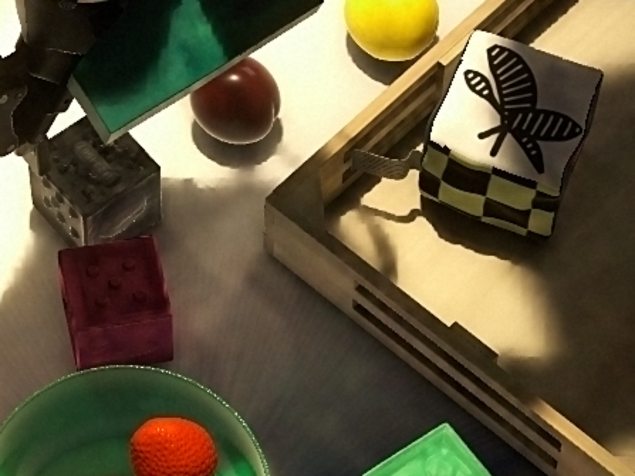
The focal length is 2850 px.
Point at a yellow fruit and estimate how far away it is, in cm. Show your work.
Pixel: (401, 3)
Edge pixels: (344, 10), (438, 10)
Size in the image = 438 − 344 = 94 px
True size ≈ 5.5 cm
Depth = focal length × true size ÷ size in the image = 2850 × 5.5 ÷ 94 = 166.8 cm
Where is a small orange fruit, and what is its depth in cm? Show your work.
Pixel: (169, 453)
Edge pixels: (129, 460), (216, 460)
Size in the image = 216 − 129 = 87 px
True size ≈ 4.6 cm
Depth = focal length × true size ÷ size in the image = 2850 × 4.6 ÷ 87 = 150.7 cm
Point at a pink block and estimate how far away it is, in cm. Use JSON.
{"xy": [138, 318], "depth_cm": 154.9}
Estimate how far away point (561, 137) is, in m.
1.571
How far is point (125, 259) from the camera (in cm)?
157.4
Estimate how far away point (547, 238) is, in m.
1.615
